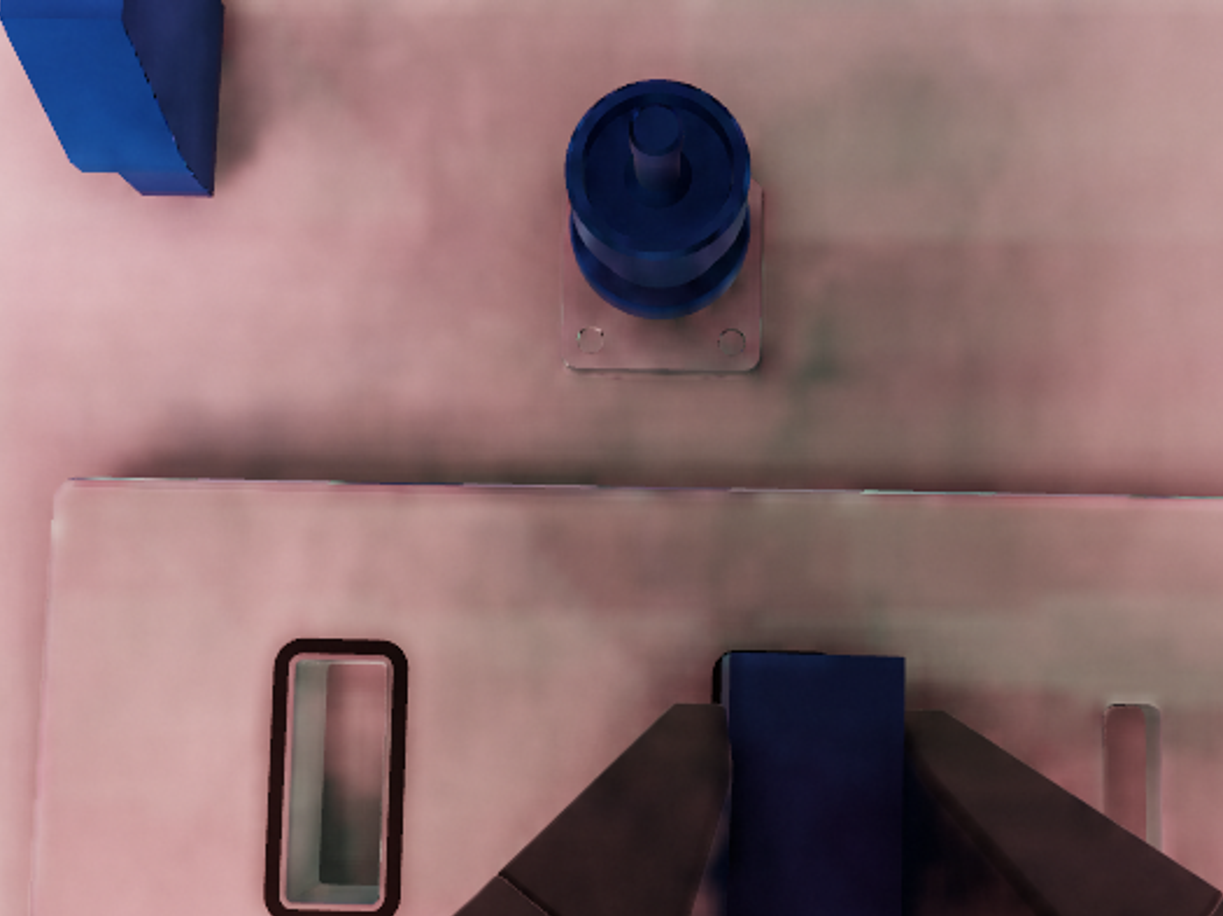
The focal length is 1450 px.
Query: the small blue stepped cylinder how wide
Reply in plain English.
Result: The real-world width of the small blue stepped cylinder is close to 1.3 centimeters.
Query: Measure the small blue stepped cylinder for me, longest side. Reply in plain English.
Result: The real-world length of the small blue stepped cylinder comes to approximately 1.9 centimeters.
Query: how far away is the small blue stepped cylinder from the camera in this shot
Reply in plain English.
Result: Relative to the camera, the small blue stepped cylinder sits at a depth of 10.2 centimeters.
